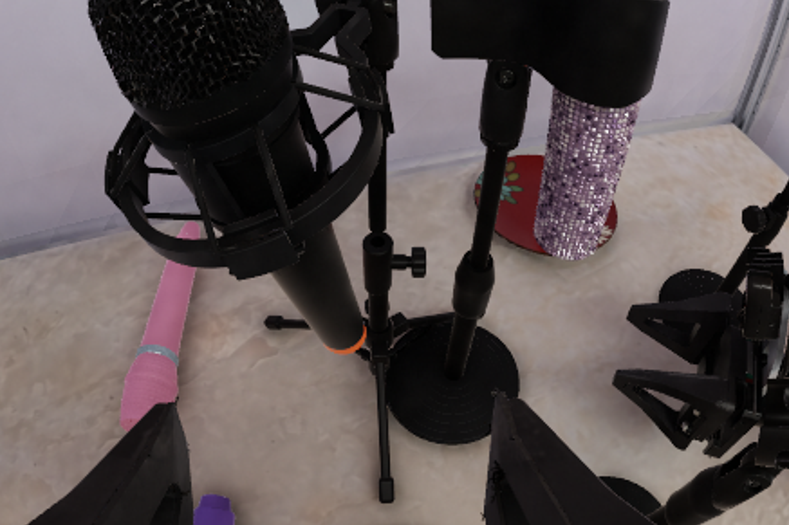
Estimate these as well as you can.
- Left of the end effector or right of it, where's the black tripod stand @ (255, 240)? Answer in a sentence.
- To grasp the black tripod stand @ (255, 240), the jaws have to slide left.
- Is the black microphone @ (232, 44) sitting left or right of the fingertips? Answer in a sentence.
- With respect to the fingers, the black microphone @ (232, 44) is located on the left.
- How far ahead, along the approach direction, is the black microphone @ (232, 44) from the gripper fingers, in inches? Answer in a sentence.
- The forward offset of the black microphone @ (232, 44) from the gripper's fingertips along the gripper's axis is 2.2 in.
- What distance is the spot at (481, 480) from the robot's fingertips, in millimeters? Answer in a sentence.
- From the fingertips, the distance to the spot at (481, 480) comes to 297 mm.
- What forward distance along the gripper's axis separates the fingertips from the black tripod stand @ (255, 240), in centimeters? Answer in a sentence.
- Measured along the approach axis, the fingertips are short of the black tripod stand @ (255, 240) by 4.9 cm.
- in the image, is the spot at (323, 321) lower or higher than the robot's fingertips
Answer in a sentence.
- The spot at (323, 321) is higher in the image.
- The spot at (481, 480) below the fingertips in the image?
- Yes.
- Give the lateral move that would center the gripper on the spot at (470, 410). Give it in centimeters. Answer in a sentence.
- Relative to the jaws, the side-to-side position of the spot at (470, 410) is 9.5 cm right.
